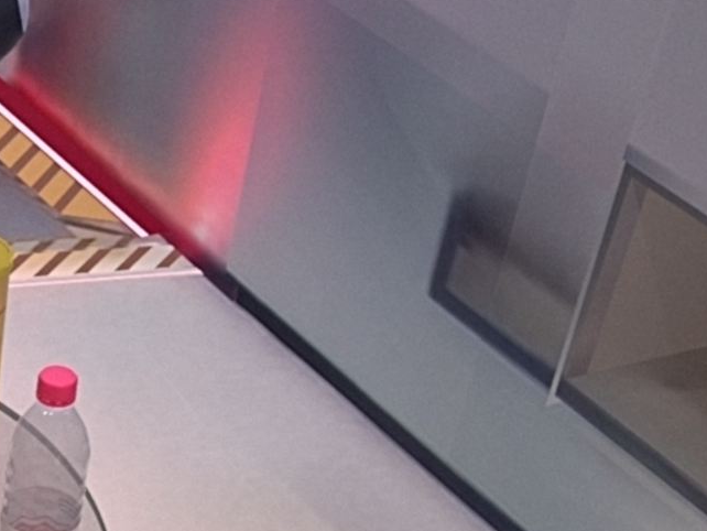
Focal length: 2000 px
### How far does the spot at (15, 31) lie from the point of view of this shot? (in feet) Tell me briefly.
Close to 4.6 ft.

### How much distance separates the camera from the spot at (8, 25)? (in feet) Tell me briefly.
It's about 4.6 ft away.

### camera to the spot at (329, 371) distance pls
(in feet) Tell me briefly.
That's 8.8 ft.

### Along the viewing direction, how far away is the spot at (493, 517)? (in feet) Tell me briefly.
8.1 ft from the camera.

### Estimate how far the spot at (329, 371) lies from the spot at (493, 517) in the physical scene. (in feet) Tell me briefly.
approx 1.1 ft

